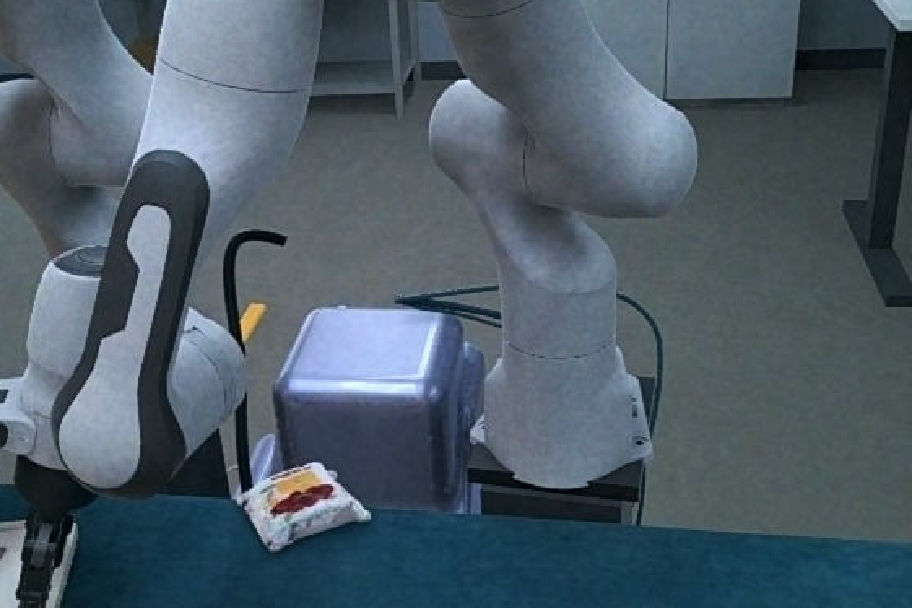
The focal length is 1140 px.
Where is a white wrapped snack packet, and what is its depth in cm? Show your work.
Position in the image: (298, 511)
Endpoints: (252, 520), (344, 490)
Apparent size = sqrt((344 - 252)^2 + (520 - 490)^2) = 97 px
True size ≈ 9.7 cm
Distance = focal length * true size / apparent size = 1140 * 9.7 / 97 = 114.0 cm
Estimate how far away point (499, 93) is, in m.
0.928
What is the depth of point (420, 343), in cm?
135.9
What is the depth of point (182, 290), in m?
0.764
